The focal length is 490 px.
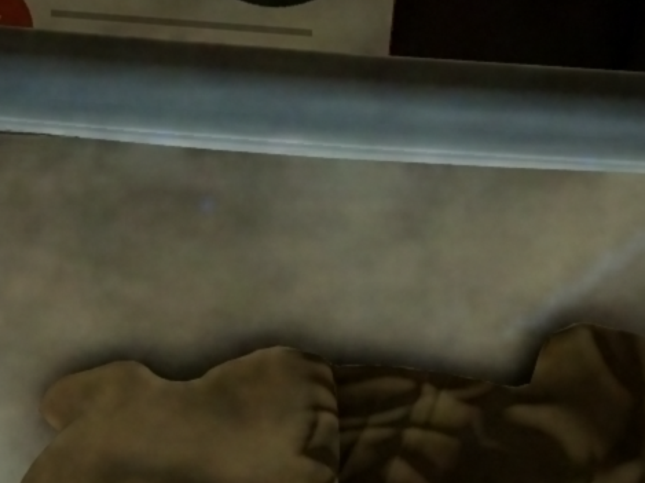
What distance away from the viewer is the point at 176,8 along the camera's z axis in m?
0.111

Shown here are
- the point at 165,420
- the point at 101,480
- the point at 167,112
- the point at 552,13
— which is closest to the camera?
the point at 167,112

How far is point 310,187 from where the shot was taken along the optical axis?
16.1 centimetres

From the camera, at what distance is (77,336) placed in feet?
0.522

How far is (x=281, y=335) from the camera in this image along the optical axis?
0.543 feet

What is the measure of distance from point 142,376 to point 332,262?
7.0cm

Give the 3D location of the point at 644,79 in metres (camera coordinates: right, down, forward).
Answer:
(0.019, -0.010, 0.032)

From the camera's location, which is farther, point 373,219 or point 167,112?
point 373,219

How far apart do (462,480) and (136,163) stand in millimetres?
136

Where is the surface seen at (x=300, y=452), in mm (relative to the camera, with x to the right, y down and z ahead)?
(-6, 55, 129)

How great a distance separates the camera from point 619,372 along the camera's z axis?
0.160 m

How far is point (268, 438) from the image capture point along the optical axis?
0.133 metres

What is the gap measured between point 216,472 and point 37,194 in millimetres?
104

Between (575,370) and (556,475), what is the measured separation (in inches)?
1.43

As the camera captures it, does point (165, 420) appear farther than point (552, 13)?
No

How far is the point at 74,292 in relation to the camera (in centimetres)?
15.7

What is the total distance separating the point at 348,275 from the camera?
0.165 m

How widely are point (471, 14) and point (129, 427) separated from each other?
15.6 cm

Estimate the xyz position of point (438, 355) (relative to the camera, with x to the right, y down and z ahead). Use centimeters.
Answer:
(3.9, 3.9, 17.1)

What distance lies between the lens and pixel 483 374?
0.174 meters

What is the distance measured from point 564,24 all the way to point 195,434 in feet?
0.532

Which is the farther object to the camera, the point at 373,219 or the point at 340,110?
the point at 373,219

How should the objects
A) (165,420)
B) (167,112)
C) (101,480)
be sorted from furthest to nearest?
(165,420)
(101,480)
(167,112)
